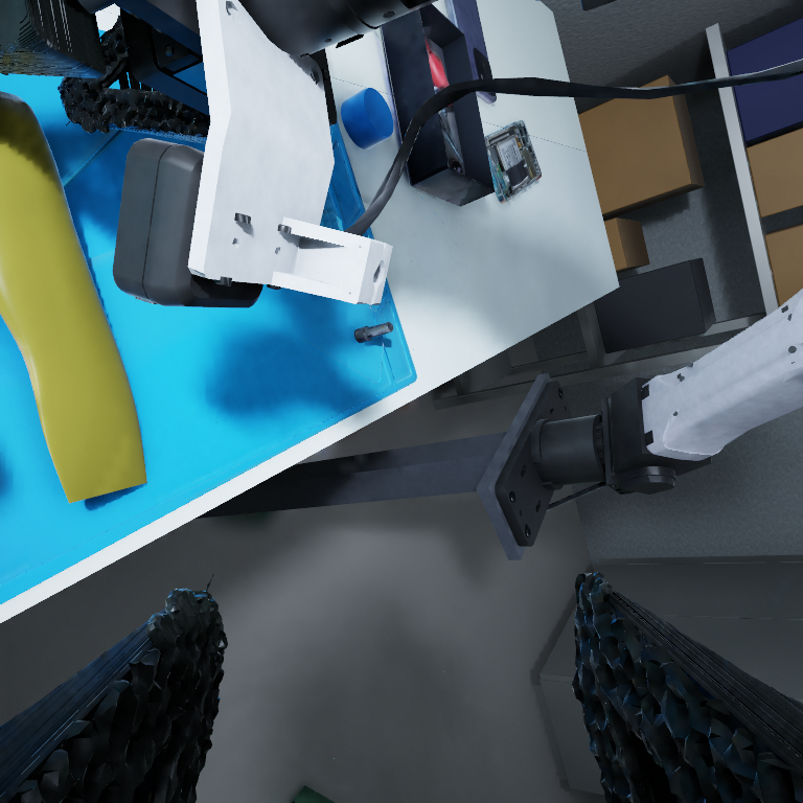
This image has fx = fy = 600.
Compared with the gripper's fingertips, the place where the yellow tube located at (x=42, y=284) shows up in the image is higher.
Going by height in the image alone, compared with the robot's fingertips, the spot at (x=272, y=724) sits lower.
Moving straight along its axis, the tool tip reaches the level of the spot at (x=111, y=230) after 8.5 in.
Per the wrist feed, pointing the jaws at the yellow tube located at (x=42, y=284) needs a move up.
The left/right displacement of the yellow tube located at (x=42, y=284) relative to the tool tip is 5.2 in left.
